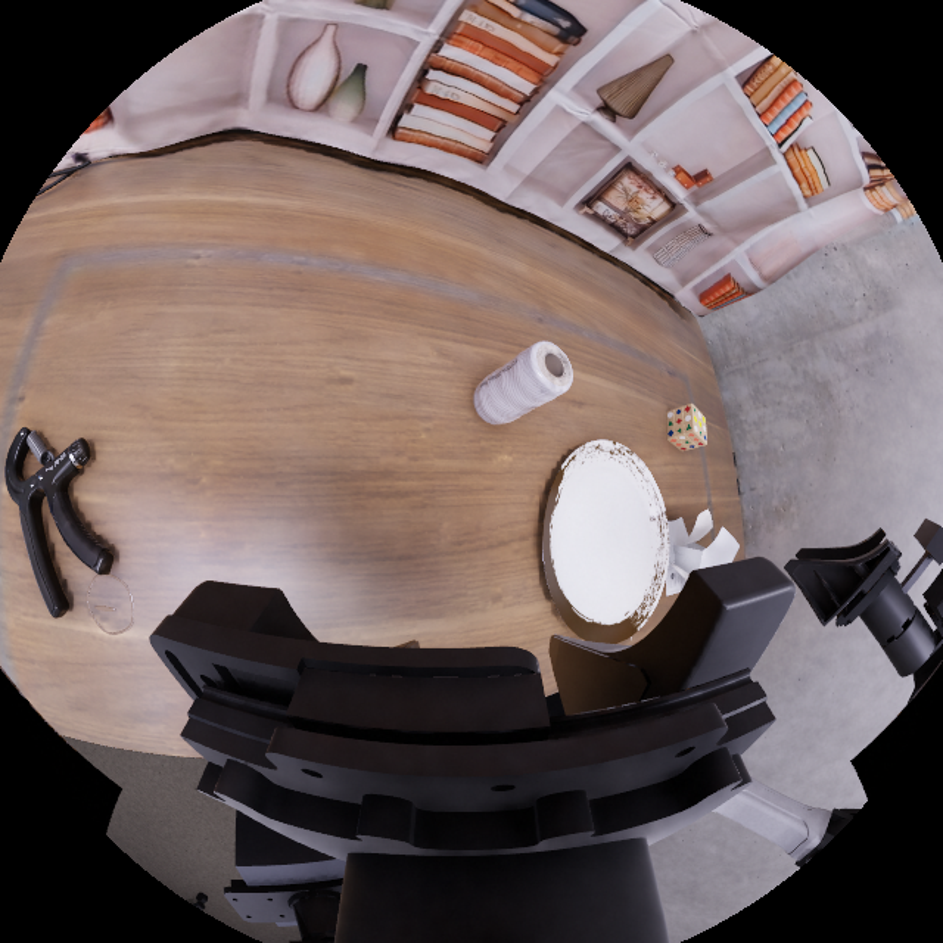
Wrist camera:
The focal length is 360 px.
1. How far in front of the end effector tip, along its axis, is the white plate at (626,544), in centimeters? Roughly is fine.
Close to 26 centimetres.
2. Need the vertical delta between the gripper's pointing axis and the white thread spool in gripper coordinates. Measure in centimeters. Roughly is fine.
Go 10 centimetres up.
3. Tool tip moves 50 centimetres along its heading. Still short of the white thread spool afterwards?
nope
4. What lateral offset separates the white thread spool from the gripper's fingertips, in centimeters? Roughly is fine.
Approximately 4 centimetres to the right.
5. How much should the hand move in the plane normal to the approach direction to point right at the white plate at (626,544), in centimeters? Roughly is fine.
It's 20 centimetres to the right and 13 centimetres down in the gripper's frame.
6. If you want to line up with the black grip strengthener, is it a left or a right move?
My answer: left.
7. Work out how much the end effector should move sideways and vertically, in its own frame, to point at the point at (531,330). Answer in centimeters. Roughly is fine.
The sideways and vertical offset from the gripper's axis to the point at (531,330) is 7 centimetres to the right and 14 centimetres up.
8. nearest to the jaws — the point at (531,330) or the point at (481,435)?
The point at (481,435) is the nearer one.
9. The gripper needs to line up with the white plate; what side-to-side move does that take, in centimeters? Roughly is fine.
For the white plate: 20 centimetres to the right.
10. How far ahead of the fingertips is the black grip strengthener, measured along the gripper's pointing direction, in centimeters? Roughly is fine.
1 centimetre or so.
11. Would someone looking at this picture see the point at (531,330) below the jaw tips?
Nope.
